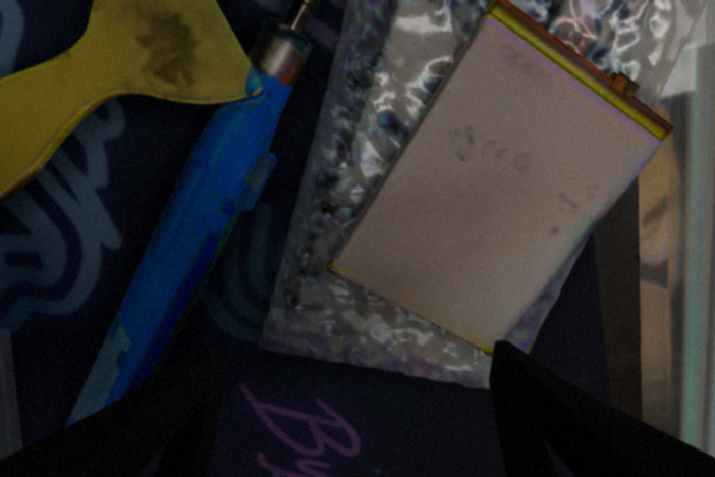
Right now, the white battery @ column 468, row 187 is 6 centimeters from the gripper tips.
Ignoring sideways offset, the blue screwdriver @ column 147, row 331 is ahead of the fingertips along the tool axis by 3 centimeters.
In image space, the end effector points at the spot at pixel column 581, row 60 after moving up.
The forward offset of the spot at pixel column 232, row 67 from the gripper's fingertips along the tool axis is 4 centimeters.
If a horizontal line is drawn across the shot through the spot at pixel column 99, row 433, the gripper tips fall above it.
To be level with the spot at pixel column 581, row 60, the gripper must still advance 4 centimeters.
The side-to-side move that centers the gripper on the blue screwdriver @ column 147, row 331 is 6 centimeters to the left.
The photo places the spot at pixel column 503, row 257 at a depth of 15 centimeters.
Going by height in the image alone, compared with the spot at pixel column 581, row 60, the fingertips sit lower.
